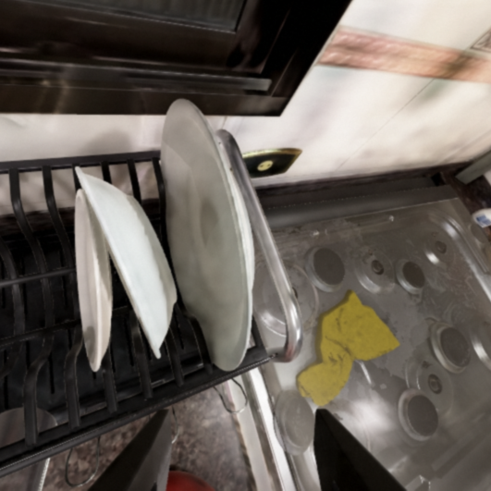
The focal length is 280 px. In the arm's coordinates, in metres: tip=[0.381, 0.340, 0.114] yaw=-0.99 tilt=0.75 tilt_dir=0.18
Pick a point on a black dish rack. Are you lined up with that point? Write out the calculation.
Black dish rack: pixel (183, 379)
Where the gripper would land if lowered straight down: (160, 385)
Gap right in the image: about 0.019 m
Gap up in the image: about 0.004 m
Image right, in the arm's axes = (cos(yaw), sin(yaw)) = (cos(-0.99), sin(-0.99)) = (0.549, -0.836)
Image up, in the arm's axes = (-sin(yaw), cos(yaw)) = (0.836, 0.549)
Move = gap right * image right + gap up * image up = 0.019 * (0.549, -0.836) + 0.004 * (0.836, 0.549) = (0.014, -0.014) m
Goal = tip + move = (0.381, 0.340) + (0.014, -0.014) = (0.395, 0.326) m
Length of the move = sqrt(0.014^2 + (-0.014)^2) = 0.01980 m
Lined up (within 0.02 m)? 0.01980 < 0.02, so yes
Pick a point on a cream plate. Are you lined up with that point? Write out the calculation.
Cream plate: pixel (98, 330)
Where the gripper would land if lowered straight down: (160, 385)
Gap right in the image: about -0.054 m
Gap up in the image: about 0.038 m
Image right, in the arm's axes = (cos(yaw), sin(yaw)) = (cos(-0.99), sin(-0.99)) = (0.549, -0.836)
Image up, in the arm's axes = (-sin(yaw), cos(yaw)) = (0.836, 0.549)
Move = gap right * image right + gap up * image up = -0.054 * (0.549, -0.836) + 0.038 * (0.836, 0.549) = (0.002, 0.066) m
Goal = tip + move = (0.381, 0.340) + (0.002, 0.066) = (0.383, 0.406) m
Length of the move = sqrt(0.002^2 + 0.066^2) = 0.066 m
Lined up (within 0.02 m)? 0.066 >= 0.02, so no
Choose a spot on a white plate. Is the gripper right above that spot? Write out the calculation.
White plate: pixel (202, 238)
Where the gripper would land if lowered straight down: (160, 385)
Gap right in the image: about 0.028 m
Gap up in the image: about 0.139 m
Image right, in the arm's axes = (cos(yaw), sin(yaw)) = (cos(-0.99), sin(-0.99)) = (0.549, -0.836)
Image up, in the arm's axes = (-sin(yaw), cos(yaw)) = (0.836, 0.549)
Move = gap right * image right + gap up * image up = 0.028 * (0.549, -0.836) + 0.139 * (0.836, 0.549) = (0.132, 0.053) m
Goal = tip + move = (0.381, 0.340) + (0.132, 0.053) = (0.513, 0.393) m
Length of the move = sqrt(0.132^2 + 0.053^2) = 0.142 m
Lined up (within 0.02 m)? 0.142 >= 0.02, so no
